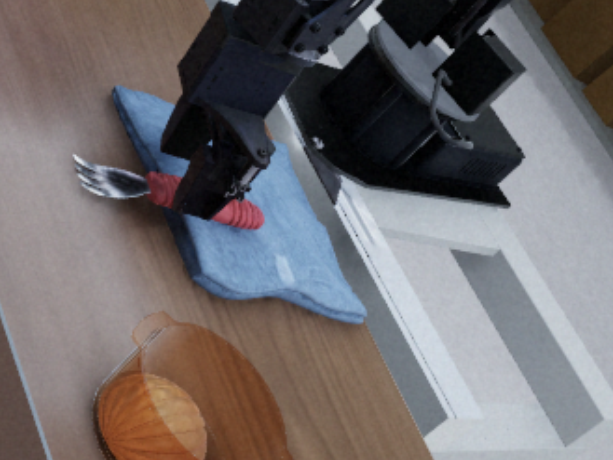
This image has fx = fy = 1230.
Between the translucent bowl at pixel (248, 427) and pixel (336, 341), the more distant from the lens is pixel (336, 341).
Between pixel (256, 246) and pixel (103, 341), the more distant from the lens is pixel (256, 246).
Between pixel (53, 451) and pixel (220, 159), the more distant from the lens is pixel (220, 159).
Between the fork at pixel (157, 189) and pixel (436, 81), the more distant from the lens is pixel (436, 81).
